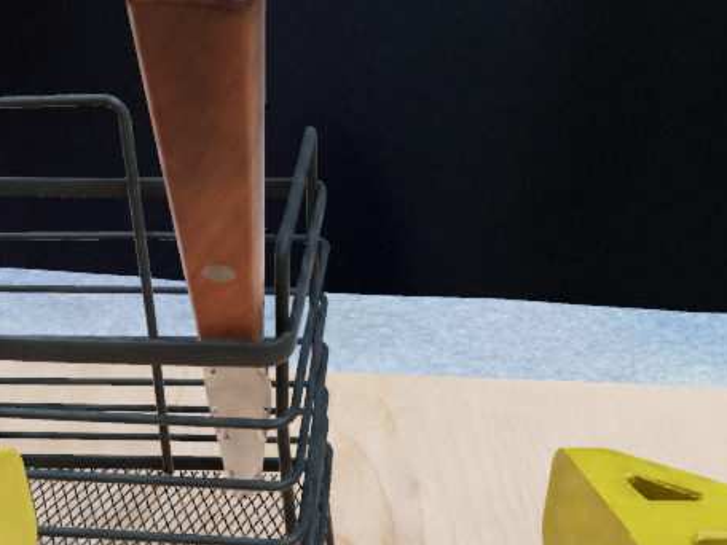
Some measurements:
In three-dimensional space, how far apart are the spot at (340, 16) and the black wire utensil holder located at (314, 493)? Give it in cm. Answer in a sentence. It's about 94.9 cm.
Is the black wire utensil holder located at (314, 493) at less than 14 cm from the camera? No.
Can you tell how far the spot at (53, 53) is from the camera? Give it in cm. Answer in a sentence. The depth is 118.8 cm.
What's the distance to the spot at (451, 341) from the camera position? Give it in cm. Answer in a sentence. I'd say 149.3 cm.
